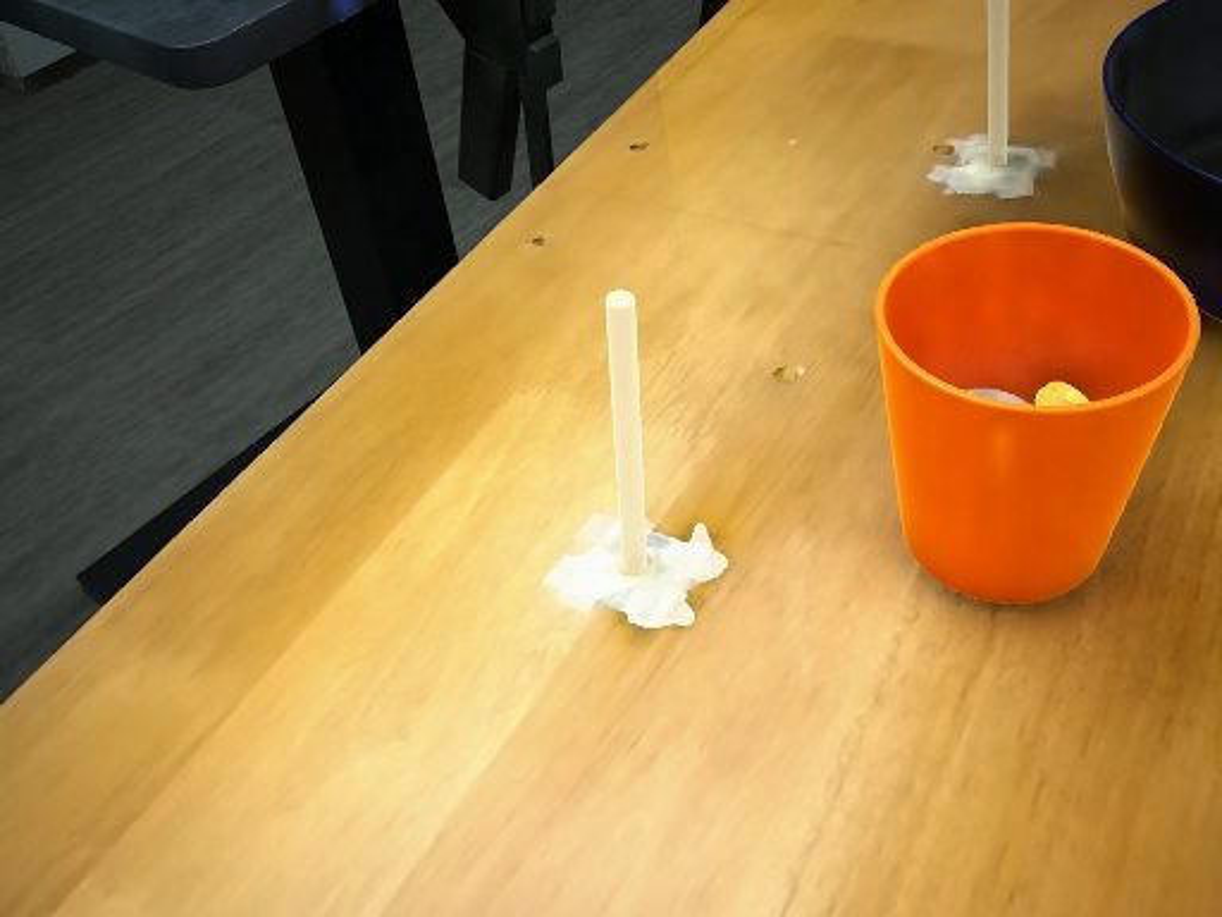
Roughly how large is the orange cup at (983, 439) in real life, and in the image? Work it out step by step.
Real span ≈ 10.1 cm
Edge pixels: (924, 570), (1078, 229)
Apparent span = √((1078 - 924)² + (570 - 229)²) = 374 px
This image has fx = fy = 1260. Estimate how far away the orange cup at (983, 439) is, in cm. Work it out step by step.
Depth = focal length · real span / apparent span = 1260 · 10.1 / 374 = 34.0 cm
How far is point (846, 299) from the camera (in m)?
0.463
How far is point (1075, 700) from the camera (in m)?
0.329
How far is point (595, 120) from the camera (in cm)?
212.6
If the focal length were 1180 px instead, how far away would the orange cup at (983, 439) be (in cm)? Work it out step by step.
Depth = focal length · real span / apparent span = 1180 · 10.1 / 374 = 31.9 cm
